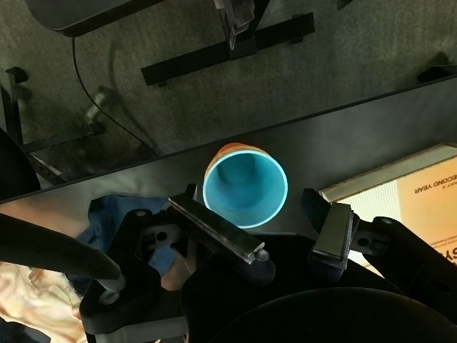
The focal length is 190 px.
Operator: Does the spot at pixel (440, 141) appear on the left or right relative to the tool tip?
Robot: right
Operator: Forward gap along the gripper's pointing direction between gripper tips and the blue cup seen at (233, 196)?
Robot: approx. 5.1 cm
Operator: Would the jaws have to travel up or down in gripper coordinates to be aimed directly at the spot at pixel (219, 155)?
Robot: up
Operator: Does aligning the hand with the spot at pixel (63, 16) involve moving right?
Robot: nope
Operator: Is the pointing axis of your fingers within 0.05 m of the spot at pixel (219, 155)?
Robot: yep
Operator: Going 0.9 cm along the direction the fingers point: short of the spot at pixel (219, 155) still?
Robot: yep
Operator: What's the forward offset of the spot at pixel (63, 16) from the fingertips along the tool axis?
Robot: approx. 5.4 cm
